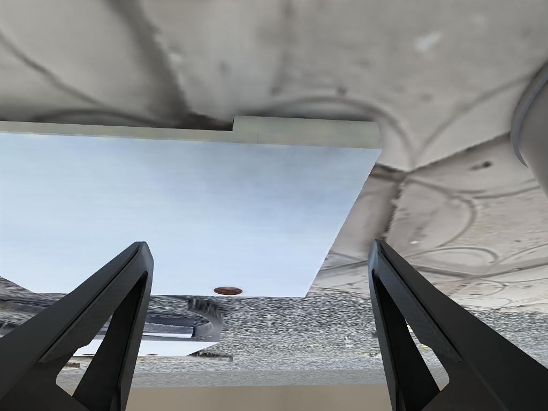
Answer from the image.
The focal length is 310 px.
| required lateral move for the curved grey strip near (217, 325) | Left |
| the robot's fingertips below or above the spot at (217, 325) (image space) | Above |
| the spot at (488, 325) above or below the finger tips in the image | Below |
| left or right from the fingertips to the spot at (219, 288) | Left |
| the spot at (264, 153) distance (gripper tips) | 5.1 centimeters |
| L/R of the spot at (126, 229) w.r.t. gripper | Left |
